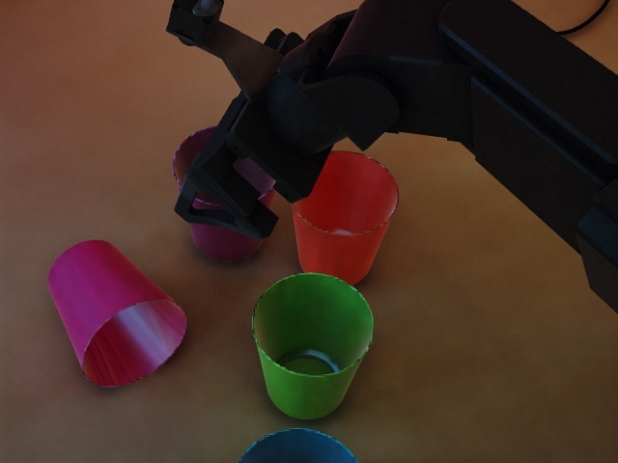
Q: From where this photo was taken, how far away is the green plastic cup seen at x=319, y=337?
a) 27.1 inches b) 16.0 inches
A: a
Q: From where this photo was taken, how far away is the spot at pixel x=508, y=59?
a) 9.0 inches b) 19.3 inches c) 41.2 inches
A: b
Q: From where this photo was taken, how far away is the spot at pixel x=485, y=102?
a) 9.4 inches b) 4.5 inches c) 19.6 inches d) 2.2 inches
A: c
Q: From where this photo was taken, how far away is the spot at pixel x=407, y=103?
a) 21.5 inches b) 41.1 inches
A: a
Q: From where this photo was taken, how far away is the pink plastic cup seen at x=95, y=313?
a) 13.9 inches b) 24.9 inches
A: b
